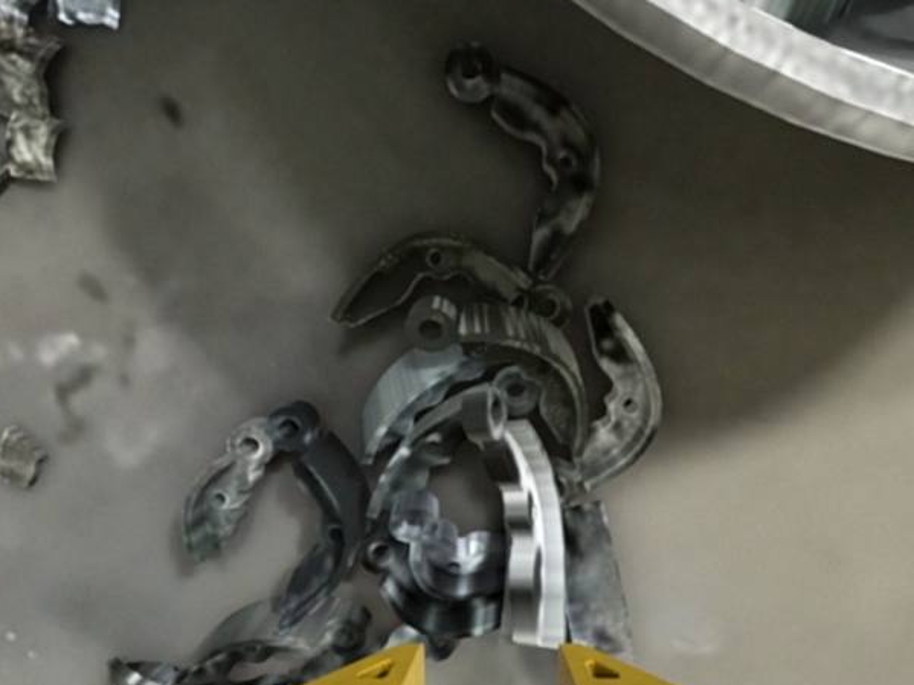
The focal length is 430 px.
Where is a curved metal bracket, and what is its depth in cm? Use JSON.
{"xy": [536, 514], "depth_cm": 15.3}
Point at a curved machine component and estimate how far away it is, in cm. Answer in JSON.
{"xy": [476, 572], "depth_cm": 16.2}
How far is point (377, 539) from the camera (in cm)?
16.2
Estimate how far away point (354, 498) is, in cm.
16.2
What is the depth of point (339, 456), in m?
0.166
